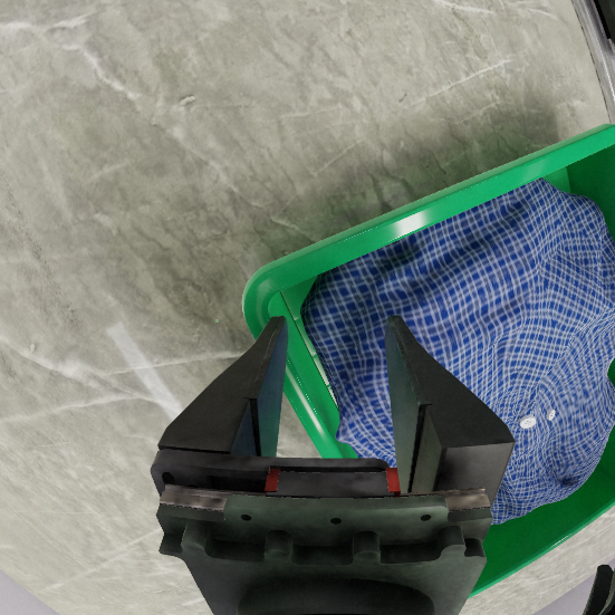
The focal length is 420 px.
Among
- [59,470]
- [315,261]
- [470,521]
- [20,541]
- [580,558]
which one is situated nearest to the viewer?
[470,521]

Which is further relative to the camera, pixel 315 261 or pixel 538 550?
pixel 538 550

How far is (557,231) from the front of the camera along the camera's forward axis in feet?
0.706

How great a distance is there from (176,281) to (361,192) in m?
0.121

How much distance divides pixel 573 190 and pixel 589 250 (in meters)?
0.063

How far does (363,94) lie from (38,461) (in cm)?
35.1

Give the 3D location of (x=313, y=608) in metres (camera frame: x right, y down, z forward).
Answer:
(0.000, 0.070, 0.080)

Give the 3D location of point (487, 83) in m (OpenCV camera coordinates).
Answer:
(0.113, -0.143, 0.224)

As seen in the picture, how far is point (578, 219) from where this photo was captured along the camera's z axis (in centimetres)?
22.4

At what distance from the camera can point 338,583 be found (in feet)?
0.282

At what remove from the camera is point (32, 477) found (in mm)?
277

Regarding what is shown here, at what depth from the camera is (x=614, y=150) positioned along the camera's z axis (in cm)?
19.7

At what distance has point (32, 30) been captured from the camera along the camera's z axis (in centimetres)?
17.4

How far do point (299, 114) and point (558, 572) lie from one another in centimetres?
68.6

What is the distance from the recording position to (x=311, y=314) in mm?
221

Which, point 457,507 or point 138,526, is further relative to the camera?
point 138,526

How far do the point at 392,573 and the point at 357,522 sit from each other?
0.018m

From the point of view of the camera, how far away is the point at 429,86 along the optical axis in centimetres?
22.1

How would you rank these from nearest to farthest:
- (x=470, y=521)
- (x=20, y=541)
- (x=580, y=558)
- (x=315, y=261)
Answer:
(x=470, y=521) < (x=315, y=261) < (x=20, y=541) < (x=580, y=558)

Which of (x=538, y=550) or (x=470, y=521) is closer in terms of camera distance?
(x=470, y=521)

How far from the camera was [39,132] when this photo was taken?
0.198m

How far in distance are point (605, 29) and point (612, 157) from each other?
12.9 centimetres

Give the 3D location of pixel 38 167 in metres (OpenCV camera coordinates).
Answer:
(-0.161, -0.079, 0.205)
